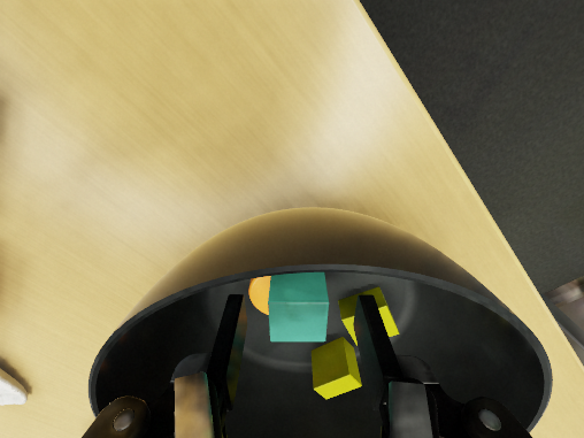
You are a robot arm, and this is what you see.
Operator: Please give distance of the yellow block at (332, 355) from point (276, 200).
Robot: About 0.11 m
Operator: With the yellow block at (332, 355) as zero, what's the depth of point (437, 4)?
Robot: About 0.71 m
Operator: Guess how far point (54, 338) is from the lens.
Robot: About 0.19 m
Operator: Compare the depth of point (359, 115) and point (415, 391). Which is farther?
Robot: Point (359, 115)
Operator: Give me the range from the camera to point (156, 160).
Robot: About 0.12 m
